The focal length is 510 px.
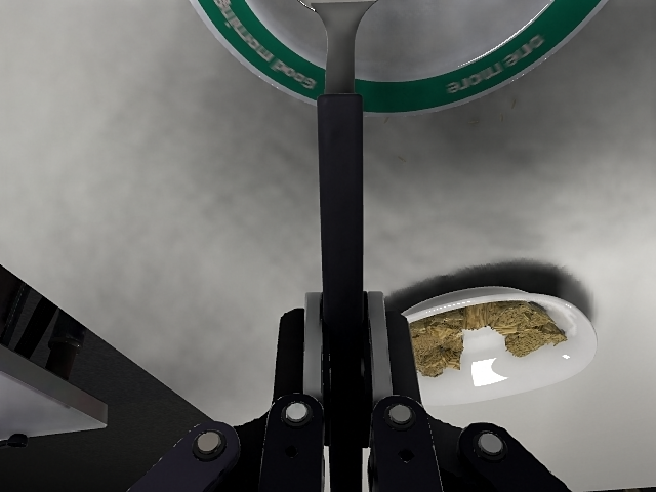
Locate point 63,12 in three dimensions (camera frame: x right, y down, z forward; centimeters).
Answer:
(-12.4, -10.9, 23.8)

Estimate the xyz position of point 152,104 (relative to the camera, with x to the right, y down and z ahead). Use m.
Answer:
(-0.097, -0.078, 0.280)

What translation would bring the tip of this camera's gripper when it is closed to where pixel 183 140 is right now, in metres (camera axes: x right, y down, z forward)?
(-0.090, -0.083, 0.149)

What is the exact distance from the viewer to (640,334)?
1.696 feet

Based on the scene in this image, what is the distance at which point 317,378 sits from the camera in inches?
4.74

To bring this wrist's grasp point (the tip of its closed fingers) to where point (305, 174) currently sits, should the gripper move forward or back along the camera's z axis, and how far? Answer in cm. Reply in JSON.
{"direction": "forward", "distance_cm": 17.4}

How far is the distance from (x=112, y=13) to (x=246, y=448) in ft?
0.71

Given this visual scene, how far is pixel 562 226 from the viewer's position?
1.225 ft

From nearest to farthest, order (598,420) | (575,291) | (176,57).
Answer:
(176,57) → (575,291) → (598,420)

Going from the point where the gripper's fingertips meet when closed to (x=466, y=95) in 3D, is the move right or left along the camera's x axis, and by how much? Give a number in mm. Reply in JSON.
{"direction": "right", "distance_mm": 56}

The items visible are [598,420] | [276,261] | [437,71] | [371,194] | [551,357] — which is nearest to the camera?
[437,71]

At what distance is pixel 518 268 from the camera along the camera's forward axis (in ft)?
1.36

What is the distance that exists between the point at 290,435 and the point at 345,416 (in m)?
0.03

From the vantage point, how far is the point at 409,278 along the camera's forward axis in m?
0.42

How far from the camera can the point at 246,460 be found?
4.27 inches

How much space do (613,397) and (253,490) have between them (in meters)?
0.68

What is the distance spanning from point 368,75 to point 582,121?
15.4 centimetres

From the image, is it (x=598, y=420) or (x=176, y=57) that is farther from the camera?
(x=598, y=420)

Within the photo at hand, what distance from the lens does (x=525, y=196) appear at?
34.7 centimetres

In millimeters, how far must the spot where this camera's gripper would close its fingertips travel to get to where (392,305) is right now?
315

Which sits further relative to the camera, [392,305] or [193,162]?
[392,305]

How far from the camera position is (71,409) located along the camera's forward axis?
596mm

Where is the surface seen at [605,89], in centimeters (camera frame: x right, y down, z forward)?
(15.2, -8.6, 27.9)

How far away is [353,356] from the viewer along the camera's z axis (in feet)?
0.44

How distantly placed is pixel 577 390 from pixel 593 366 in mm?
72

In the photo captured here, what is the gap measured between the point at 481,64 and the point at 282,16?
0.08 m

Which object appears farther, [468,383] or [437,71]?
[468,383]
